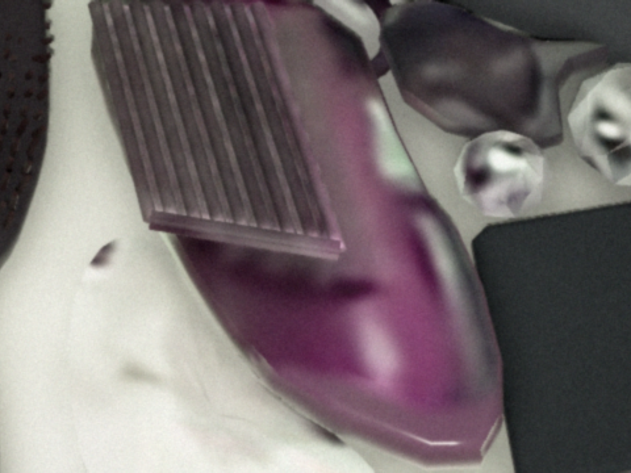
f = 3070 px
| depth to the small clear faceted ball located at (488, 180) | 874 mm |
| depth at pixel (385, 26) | 895 mm |
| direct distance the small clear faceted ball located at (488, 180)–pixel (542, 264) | 29 mm |
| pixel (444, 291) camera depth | 854 mm |
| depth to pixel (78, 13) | 905 mm |
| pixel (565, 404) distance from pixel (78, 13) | 187 mm |
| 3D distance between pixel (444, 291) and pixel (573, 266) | 42 mm |
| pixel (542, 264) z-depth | 870 mm |
